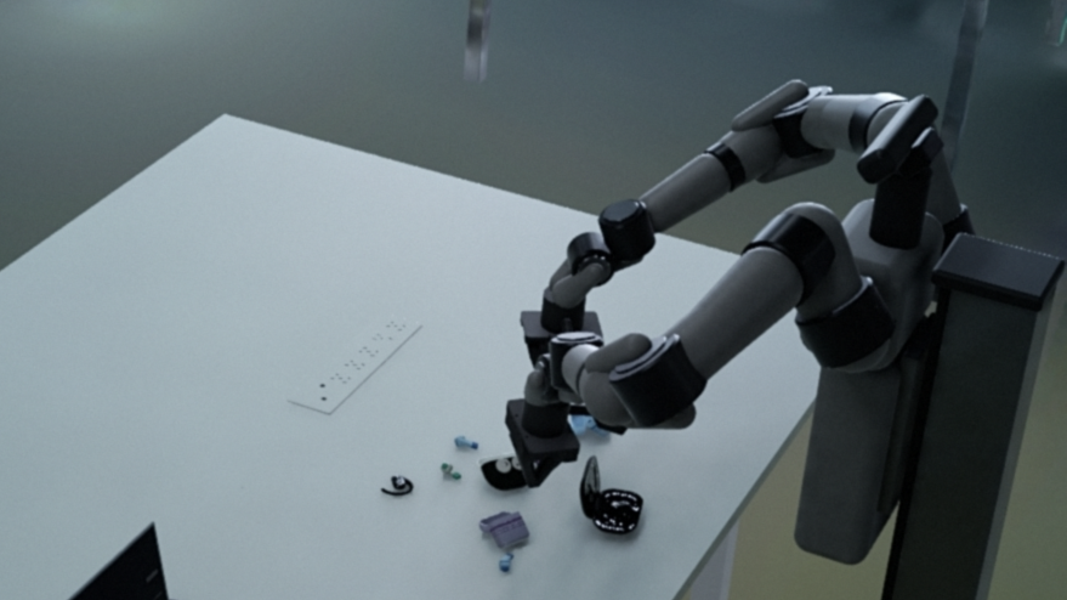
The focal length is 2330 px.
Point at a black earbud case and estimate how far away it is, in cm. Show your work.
Pixel: (613, 515)
Edges: (581, 479), (635, 527)
Apparent size = √((635 - 581)² + (527 - 479)²) = 72 px
Actual size ≈ 9.6 cm
Distance from the camera = focal length · actual size / apparent size = 2330 · 9.6 / 72 = 310.7 cm
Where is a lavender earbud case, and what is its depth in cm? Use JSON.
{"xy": [514, 524], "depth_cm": 295.5}
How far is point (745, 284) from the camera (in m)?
2.47
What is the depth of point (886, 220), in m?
2.64
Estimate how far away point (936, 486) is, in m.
2.75
